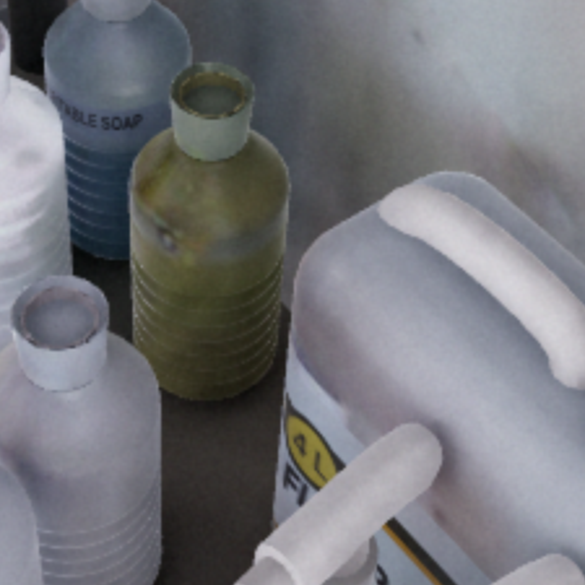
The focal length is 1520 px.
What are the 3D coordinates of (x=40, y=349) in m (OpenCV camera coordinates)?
(-0.107, 0.024, 0.648)

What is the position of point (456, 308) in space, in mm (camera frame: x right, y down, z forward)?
(65, 6, 600)

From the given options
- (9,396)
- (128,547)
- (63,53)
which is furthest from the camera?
(63,53)

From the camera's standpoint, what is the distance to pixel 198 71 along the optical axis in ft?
2.521

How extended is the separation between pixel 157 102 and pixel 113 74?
0.033 meters

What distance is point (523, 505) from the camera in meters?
0.564

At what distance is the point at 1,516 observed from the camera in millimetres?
649

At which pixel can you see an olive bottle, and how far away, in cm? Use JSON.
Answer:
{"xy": [219, 282], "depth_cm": 80.5}

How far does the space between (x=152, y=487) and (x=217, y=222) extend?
0.137 m

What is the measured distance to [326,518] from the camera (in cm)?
54.0

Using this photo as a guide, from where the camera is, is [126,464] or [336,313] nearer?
[336,313]

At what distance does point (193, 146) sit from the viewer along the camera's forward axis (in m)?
0.760

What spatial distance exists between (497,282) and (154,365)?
338 mm

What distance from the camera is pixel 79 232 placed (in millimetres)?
945

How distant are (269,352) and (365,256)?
281 mm

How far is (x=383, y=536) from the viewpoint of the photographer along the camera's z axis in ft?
2.194

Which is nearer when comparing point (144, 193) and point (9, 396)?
point (9, 396)

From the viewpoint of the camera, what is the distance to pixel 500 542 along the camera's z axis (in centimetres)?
58.5
